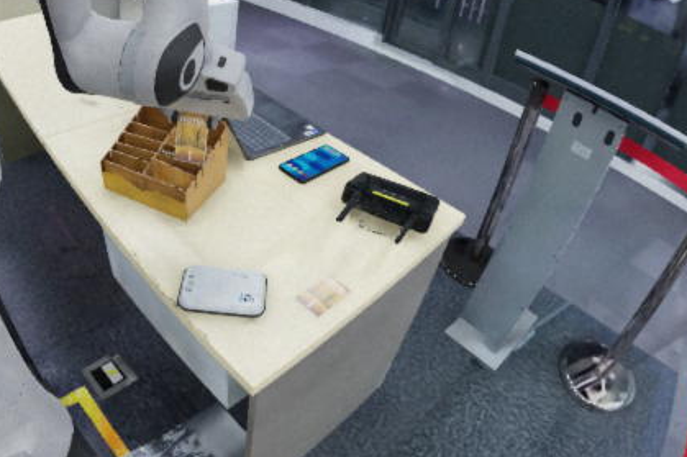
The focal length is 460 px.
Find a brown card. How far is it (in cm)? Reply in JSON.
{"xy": [313, 300], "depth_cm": 71.6}
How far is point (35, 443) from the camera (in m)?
0.363
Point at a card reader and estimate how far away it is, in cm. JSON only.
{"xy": [243, 285], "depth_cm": 69.6}
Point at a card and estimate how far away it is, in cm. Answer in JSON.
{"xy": [197, 131], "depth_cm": 75.0}
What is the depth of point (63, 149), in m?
0.961
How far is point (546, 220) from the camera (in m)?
1.272
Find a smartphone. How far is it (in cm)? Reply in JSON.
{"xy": [307, 162], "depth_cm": 103.5}
